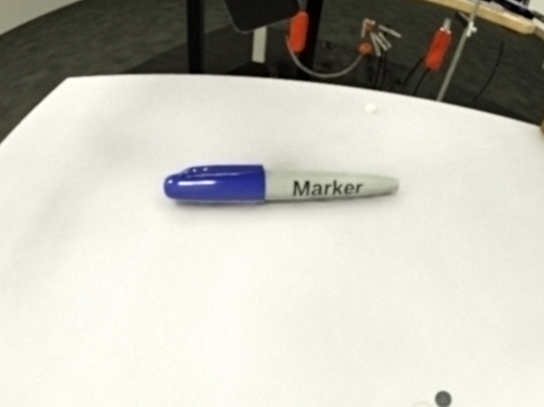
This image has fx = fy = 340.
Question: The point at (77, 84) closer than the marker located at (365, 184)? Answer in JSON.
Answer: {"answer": false}

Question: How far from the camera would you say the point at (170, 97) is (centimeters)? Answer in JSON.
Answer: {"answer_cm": 26.6}

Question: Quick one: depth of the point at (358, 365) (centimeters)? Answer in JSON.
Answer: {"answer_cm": 12.7}

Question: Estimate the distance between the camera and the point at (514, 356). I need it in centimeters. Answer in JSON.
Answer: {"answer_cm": 12.4}

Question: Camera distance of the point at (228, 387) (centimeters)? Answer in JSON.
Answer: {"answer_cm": 11.9}

